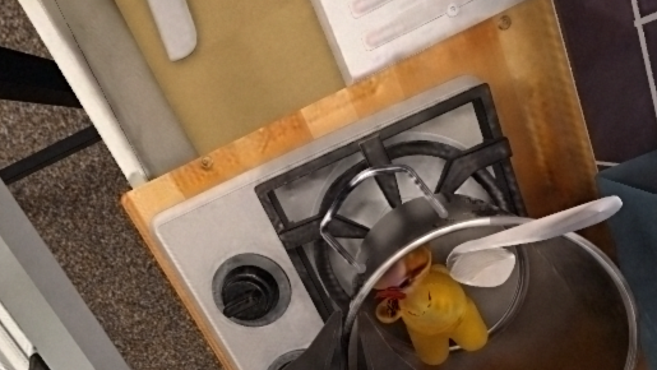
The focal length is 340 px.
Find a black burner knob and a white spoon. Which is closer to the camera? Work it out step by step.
Black burner knob: at (258, 291), depth ≈ 19.6 cm
White spoon: at (468, 263), depth ≈ 15.8 cm
Depths: 15.8 < 19.6
Closer to the camera: white spoon
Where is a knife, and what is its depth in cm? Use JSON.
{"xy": [174, 26], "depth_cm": 27.2}
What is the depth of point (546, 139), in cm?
20.1
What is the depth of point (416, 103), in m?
0.186
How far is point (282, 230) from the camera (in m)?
0.189
